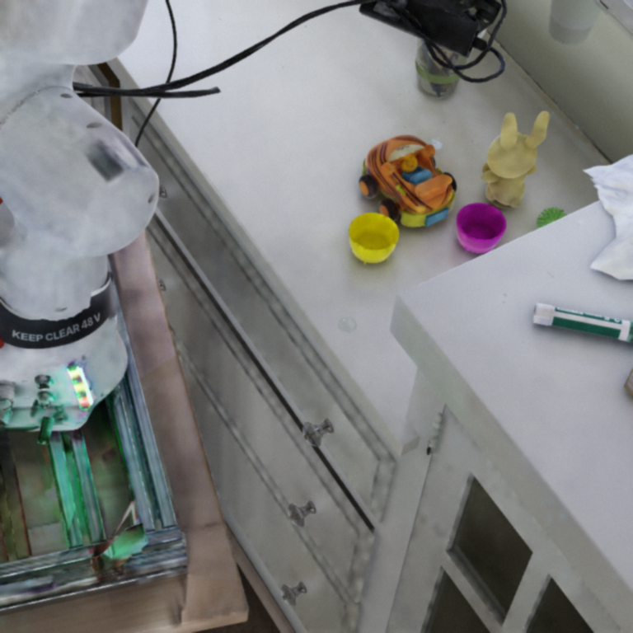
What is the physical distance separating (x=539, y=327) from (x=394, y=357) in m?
0.261

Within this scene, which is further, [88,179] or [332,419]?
[332,419]

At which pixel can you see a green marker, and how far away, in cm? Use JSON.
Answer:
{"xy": [558, 316], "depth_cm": 129.8}

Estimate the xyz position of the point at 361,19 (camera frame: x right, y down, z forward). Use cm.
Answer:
(6.1, -40.3, 186.2)

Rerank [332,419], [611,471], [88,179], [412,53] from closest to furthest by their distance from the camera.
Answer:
1. [88,179]
2. [611,471]
3. [332,419]
4. [412,53]

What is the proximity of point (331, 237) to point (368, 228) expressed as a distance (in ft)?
0.146

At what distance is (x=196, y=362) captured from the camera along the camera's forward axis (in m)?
2.043

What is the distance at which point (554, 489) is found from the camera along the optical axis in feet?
3.960

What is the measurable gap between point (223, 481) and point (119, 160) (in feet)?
3.709

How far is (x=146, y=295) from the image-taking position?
5.244 ft

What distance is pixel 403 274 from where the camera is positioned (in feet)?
5.276

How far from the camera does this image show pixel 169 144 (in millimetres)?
1813

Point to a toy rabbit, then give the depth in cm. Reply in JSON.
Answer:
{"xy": [506, 184], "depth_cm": 164.7}

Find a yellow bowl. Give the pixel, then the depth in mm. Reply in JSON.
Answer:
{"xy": [370, 233], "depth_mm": 1634}

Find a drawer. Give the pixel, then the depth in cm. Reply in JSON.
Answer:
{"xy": [344, 433], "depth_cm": 164.4}

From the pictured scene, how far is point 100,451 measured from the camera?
57.90 inches

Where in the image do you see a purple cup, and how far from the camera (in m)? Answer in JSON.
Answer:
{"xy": [487, 219], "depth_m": 1.649}

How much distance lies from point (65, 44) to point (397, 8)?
542 mm

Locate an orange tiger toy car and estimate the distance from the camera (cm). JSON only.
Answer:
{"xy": [422, 181], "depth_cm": 162.5}

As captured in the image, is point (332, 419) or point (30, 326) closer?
point (30, 326)

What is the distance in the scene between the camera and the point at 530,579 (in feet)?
4.544

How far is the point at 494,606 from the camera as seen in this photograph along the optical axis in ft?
4.961

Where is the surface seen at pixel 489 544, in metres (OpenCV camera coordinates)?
(0.184, 0.242, 1.460)
